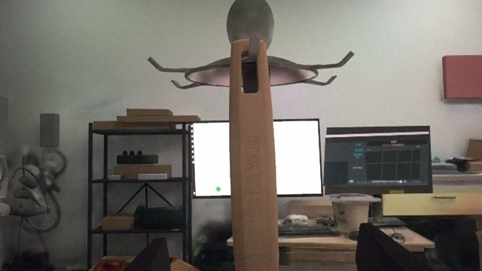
1. Work out how much the end effector should move sideways and vertically to point at pixel x=264, y=66.
right: 0.6 cm, up: 1.8 cm
2. Can you confirm the jaws are lined up with pixel x=267, y=6 to within 2 cm? Yes or no?
no
3. How far left or right of the fingertips is the egg separator located at x=248, y=239?
left: 0.2 cm
4. What's the lateral misalignment of pixel x=263, y=112 relative to the jaws?
right: 0.5 cm
5. How much more must the gripper move forward for its fingers to be level with the egg separator located at x=248, y=239?
5.7 cm
6. How far is it, along the gripper's heading, from the fingertips to pixel x=263, y=112?
8.9 cm
